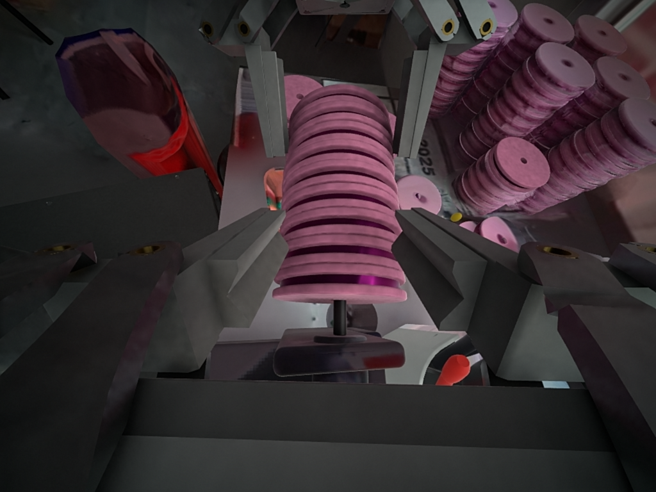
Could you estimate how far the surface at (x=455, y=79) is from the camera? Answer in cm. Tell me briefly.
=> The surface at (x=455, y=79) lies at roughly 39.2 cm from the camera.
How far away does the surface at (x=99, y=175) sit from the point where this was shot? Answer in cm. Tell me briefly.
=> The camera is separated from the surface at (x=99, y=175) by 90.7 cm.
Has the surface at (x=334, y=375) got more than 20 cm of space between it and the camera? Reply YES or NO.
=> NO
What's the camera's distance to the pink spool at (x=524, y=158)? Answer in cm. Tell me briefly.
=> The pink spool at (x=524, y=158) lies at roughly 32.2 cm from the camera.
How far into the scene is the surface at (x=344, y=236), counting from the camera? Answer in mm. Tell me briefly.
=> In camera coordinates, the surface at (x=344, y=236) has a depth of 116 mm.
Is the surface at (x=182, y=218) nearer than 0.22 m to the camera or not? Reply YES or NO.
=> NO
